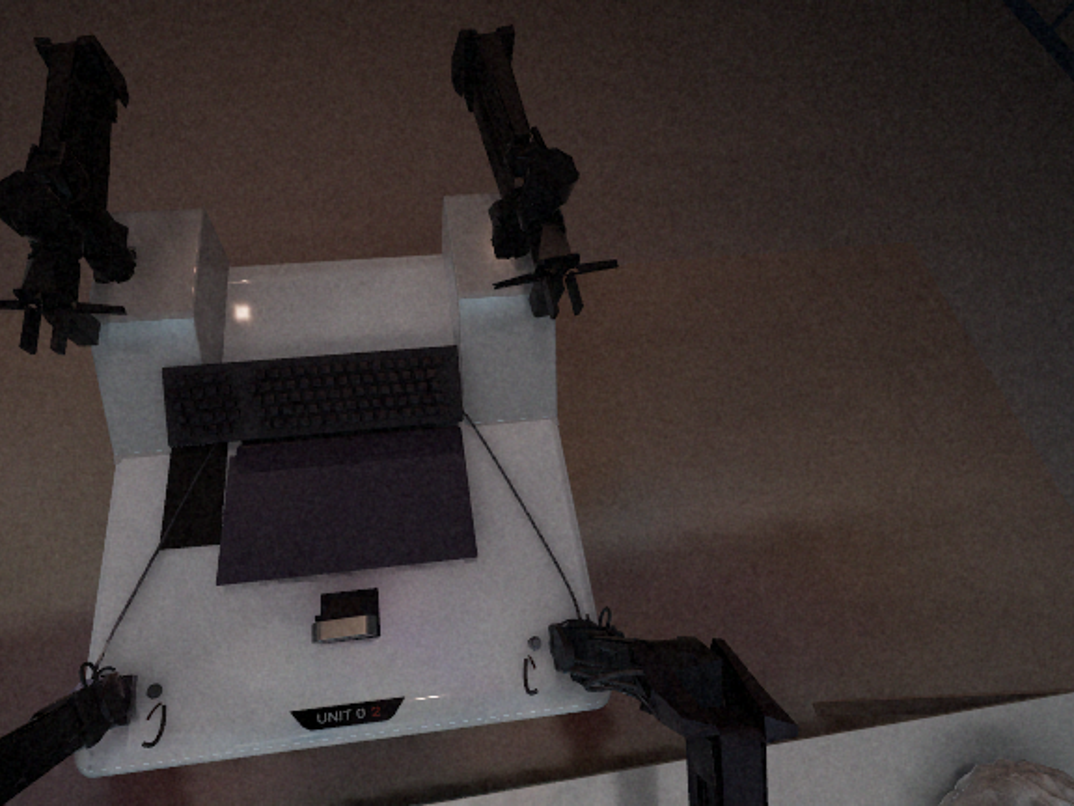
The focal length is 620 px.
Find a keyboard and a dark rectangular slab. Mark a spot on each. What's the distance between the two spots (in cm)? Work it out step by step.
Keyboard: at (248, 415), depth ≈ 92.0 cm
Dark rectangular slab: at (289, 510), depth ≈ 89.3 cm
Difference in the image plane ≈ 15.3 cm
Depth difference = 92.0 - 89.3 = 2.7 cm
Total distance = √(difference in the image plane² + depth difference²) = √(15.3² + 2.7²) = 15.5 cm
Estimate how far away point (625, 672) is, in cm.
48.4
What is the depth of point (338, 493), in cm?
91.1
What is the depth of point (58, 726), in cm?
61.9
